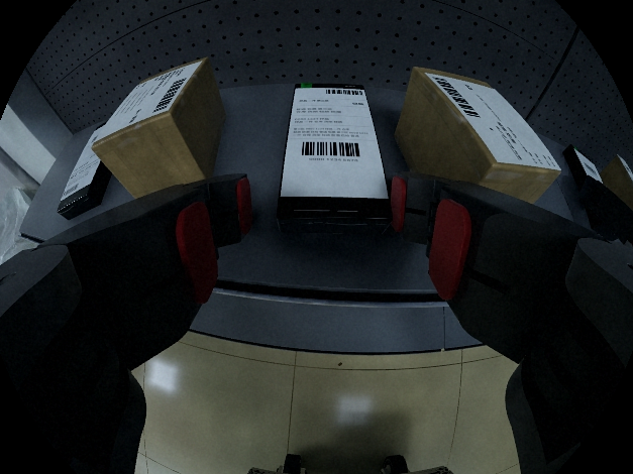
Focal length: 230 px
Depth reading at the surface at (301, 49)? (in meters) Around 0.236 m
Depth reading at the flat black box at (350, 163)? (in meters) Around 0.167 m
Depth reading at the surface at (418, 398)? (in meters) Around 0.604 m
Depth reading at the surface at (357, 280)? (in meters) Around 0.156 m
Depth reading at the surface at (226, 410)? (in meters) Around 0.597 m
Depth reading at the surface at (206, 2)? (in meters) Around 0.157 m
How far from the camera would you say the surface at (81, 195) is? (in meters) Around 0.170 m
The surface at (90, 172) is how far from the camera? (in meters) Around 0.184 m
